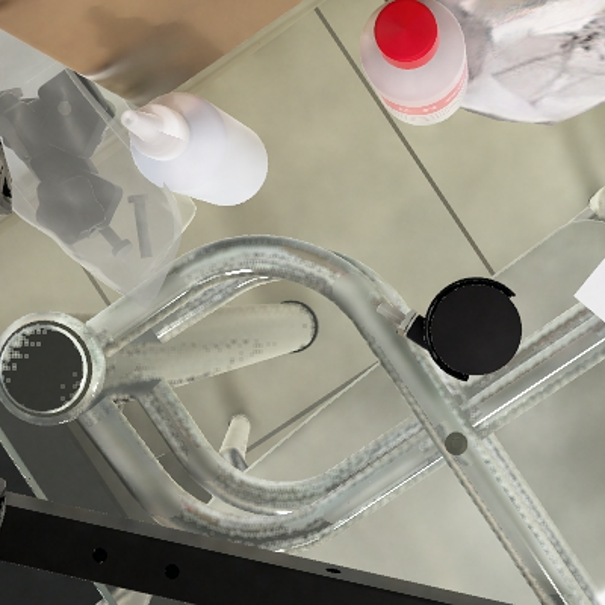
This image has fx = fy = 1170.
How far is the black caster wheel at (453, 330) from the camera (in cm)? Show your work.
Actual size ≈ 4.1 cm
Edges: (442, 288), (467, 379)
Size in pixels = √((467 - 442)² + (379 - 288)²) = 94 px
Depth = focal length · actual size / size in pixels = 1170 · 4.1 / 94 = 51.0 cm
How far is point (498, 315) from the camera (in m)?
0.493
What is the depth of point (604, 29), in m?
0.495
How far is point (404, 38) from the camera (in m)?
0.424
